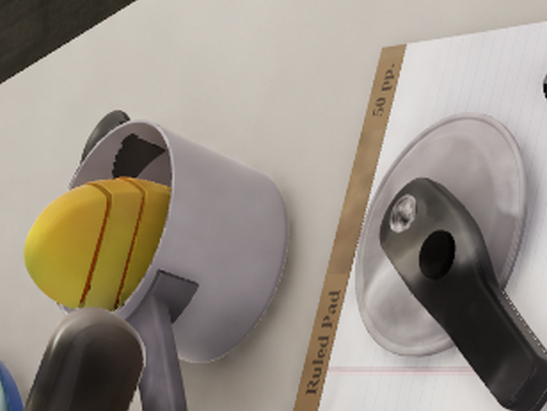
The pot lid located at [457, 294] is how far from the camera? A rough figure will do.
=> 1.3m
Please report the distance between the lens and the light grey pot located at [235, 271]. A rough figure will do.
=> 1.5m
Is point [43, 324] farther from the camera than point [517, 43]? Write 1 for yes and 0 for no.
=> 1
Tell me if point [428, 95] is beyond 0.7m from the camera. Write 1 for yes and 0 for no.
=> 1
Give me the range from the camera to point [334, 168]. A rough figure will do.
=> 1.5m
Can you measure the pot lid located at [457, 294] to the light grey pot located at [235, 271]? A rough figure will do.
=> 0.2m
